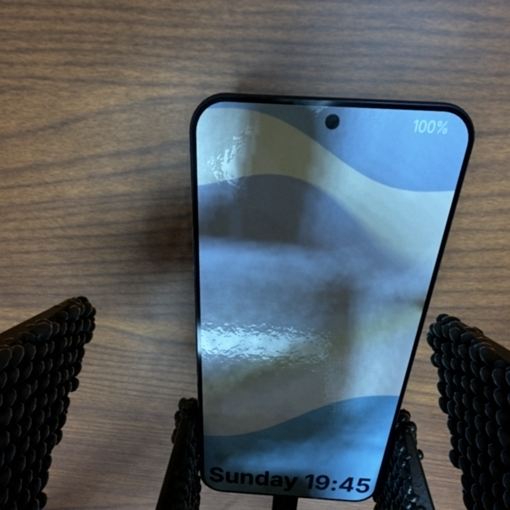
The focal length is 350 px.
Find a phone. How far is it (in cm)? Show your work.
Location: (313, 275)
Opposite edges: (194, 292), (429, 303)
Size in the image = √((429 − 194)² + (303 − 292)²) = 235 px
True size ≈ 7.5 cm
Distance from the camera = focal length × true size ÷ size in the image = 350 × 7.5 ÷ 235 = 11.2 cm
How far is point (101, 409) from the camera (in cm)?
23.7
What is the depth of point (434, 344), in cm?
10.2
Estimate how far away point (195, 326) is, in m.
0.120
